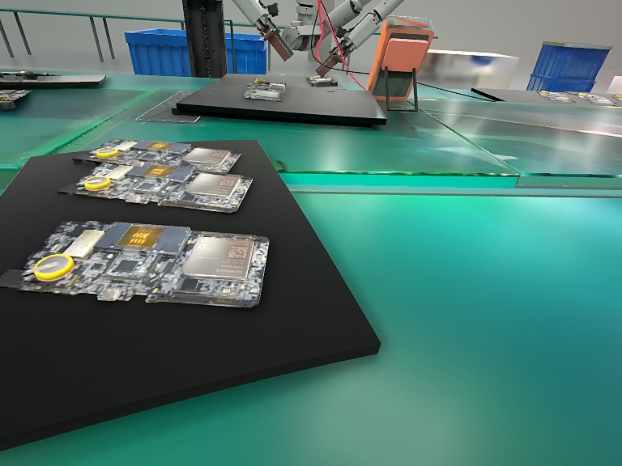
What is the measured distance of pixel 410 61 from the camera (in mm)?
697

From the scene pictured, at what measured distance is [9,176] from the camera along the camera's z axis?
0.361 meters

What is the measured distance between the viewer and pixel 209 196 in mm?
305

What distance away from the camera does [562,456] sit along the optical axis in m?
0.166

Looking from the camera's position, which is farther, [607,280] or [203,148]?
[203,148]

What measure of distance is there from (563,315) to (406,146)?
1.069 ft

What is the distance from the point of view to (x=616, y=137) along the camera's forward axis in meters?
0.620

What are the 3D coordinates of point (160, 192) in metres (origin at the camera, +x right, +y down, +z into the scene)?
(-0.134, -0.037, 0.303)

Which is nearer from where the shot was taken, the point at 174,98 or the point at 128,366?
the point at 128,366

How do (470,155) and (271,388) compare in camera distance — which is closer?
(271,388)

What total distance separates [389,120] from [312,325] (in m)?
0.531

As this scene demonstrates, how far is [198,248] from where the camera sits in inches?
9.44

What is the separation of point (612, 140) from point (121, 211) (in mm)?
780

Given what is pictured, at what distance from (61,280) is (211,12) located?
1366 mm

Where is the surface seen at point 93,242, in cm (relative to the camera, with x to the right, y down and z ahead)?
(-15.1, 0.6, 23.5)

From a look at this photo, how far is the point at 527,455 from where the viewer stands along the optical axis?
6.53 inches

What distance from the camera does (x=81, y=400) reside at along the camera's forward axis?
0.505 ft

